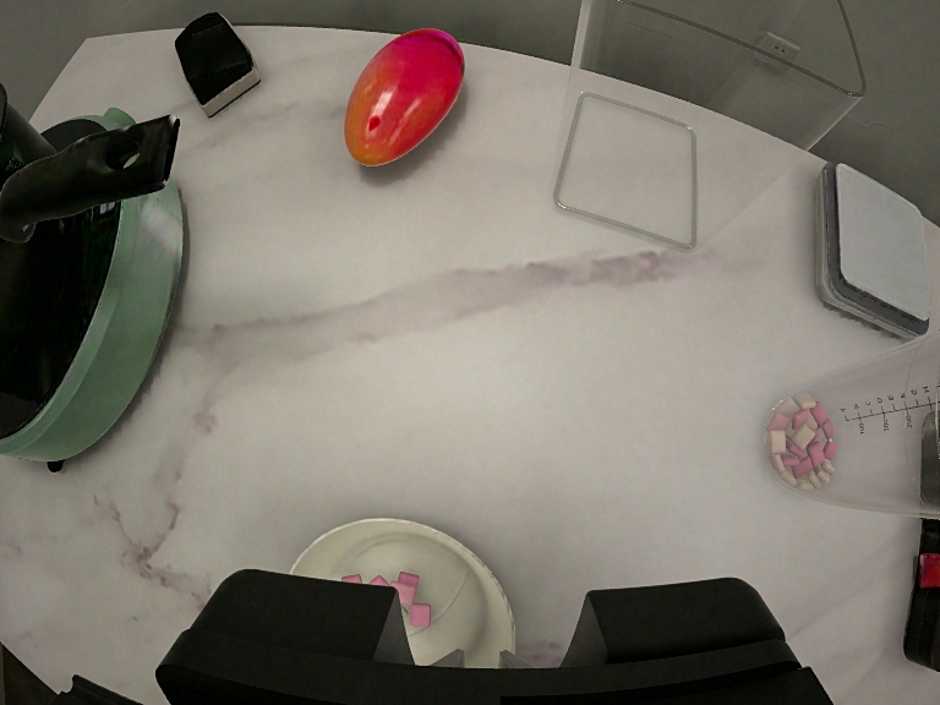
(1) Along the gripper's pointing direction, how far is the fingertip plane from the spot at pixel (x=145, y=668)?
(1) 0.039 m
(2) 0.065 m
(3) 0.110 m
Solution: (2) 0.065 m
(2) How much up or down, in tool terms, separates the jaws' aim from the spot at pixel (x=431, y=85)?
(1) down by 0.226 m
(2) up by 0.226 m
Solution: (2) up by 0.226 m
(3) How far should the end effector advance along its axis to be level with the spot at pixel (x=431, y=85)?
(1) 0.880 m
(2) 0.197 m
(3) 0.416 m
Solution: (2) 0.197 m
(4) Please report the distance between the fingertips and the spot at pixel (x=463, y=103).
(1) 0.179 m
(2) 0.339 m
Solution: (2) 0.339 m
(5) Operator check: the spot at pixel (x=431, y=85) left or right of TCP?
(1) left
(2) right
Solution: (1) left
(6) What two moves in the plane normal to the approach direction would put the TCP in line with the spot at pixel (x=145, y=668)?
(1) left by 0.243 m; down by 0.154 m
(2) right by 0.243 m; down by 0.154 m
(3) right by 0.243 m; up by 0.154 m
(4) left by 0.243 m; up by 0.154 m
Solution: (1) left by 0.243 m; down by 0.154 m
